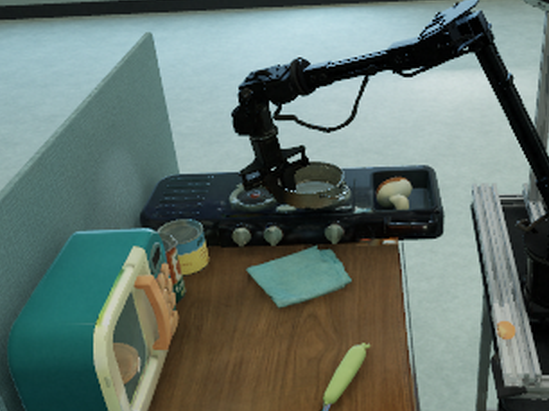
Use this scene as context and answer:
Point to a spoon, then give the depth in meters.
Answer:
(331, 395), 0.765 meters

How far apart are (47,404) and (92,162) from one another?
35.8 centimetres

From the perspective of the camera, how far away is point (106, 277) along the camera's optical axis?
0.76 meters

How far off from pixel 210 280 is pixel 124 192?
0.20 m

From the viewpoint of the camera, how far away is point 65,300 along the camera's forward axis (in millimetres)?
728

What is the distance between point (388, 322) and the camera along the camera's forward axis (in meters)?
0.88

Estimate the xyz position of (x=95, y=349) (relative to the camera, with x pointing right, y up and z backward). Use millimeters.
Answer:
(-169, -137, -682)

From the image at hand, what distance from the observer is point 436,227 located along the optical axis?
99.6 cm

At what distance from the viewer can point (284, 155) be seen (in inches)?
38.20

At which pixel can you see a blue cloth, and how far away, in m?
[325,279], 0.963 m

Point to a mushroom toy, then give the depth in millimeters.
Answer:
(392, 192), 1079 millimeters

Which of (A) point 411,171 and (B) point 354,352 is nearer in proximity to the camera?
(B) point 354,352

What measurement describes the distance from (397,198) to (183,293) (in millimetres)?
350

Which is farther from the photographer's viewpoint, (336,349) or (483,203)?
(483,203)

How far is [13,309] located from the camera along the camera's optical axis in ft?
2.45

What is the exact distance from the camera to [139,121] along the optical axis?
1.16m

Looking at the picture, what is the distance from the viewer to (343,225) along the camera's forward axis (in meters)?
1.03

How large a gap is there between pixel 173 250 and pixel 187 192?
222mm

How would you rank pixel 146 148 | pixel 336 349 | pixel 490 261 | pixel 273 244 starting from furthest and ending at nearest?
pixel 146 148 → pixel 273 244 → pixel 490 261 → pixel 336 349

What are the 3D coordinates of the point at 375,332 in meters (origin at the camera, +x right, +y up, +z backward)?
(0.127, -0.160, -0.865)
